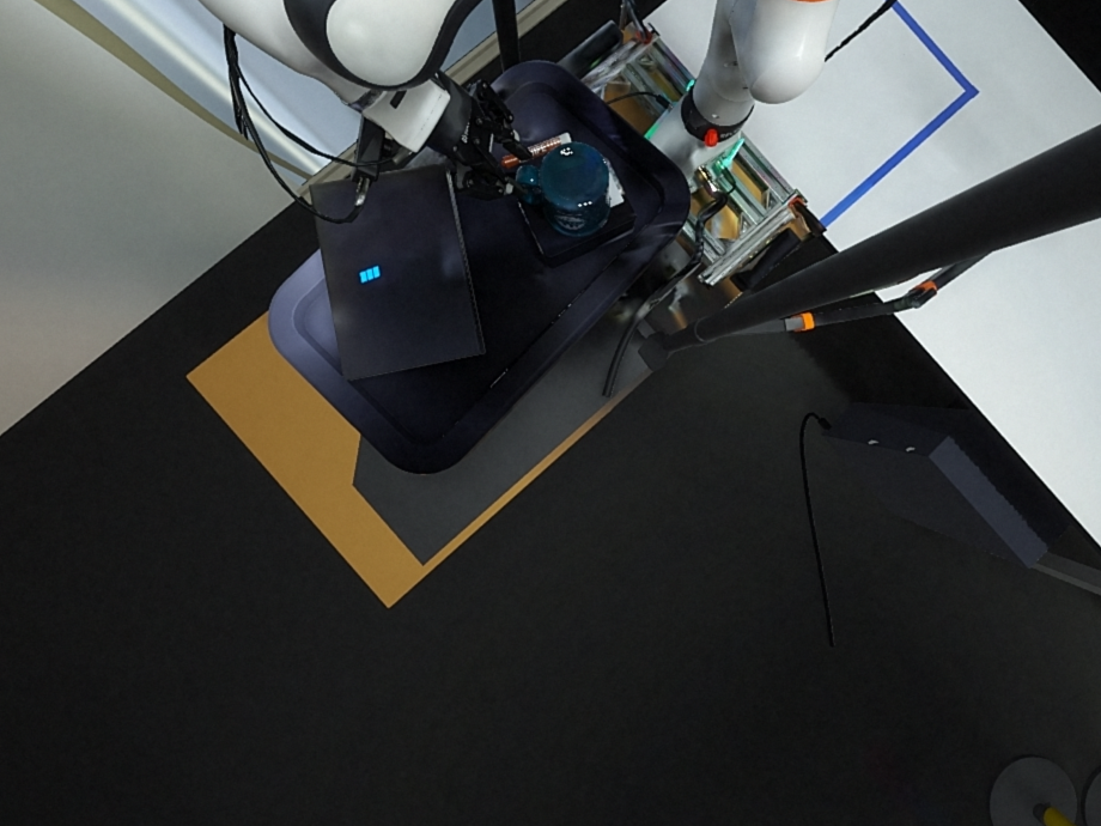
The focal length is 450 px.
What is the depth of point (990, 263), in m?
1.032
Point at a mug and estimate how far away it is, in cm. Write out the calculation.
Position in the image: (564, 176)
Edge pixels: (548, 152), (594, 233)
Size in pixels = sqrt((594 - 548)^2 + (233 - 152)^2) = 93 px
Actual size ≈ 13.1 cm
Distance from the camera = focal length * actual size / size in pixels = 450 * 13.1 / 93 = 63.4 cm
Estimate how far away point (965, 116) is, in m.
1.049
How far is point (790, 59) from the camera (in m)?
0.560
